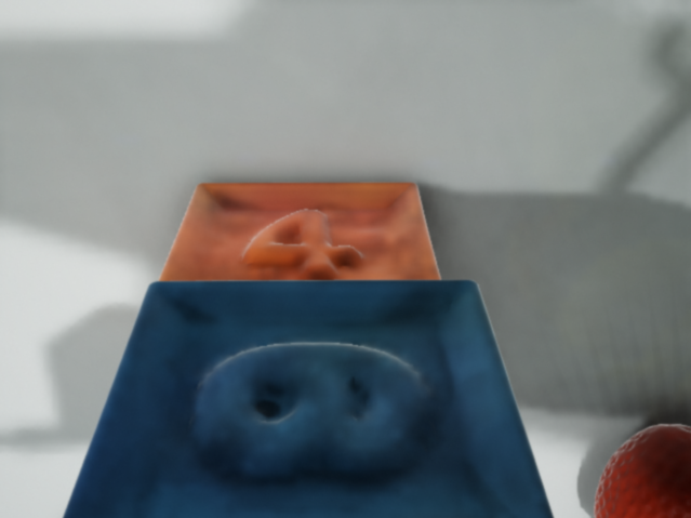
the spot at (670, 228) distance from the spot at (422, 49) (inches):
3.1
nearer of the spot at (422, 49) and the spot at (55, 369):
spot at (422, 49)
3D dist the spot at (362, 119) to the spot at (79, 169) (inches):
2.7
